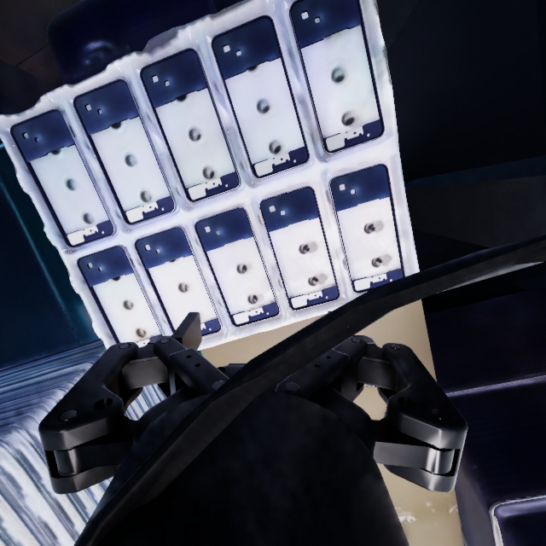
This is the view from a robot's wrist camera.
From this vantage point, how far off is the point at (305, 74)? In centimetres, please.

33.0

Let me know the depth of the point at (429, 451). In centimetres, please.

9.3

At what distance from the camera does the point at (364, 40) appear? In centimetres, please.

31.9

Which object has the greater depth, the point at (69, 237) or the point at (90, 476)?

point at (69, 237)

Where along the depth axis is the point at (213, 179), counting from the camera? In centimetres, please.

37.2

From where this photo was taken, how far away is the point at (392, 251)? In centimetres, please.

39.3

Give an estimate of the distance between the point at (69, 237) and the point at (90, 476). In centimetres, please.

38.8

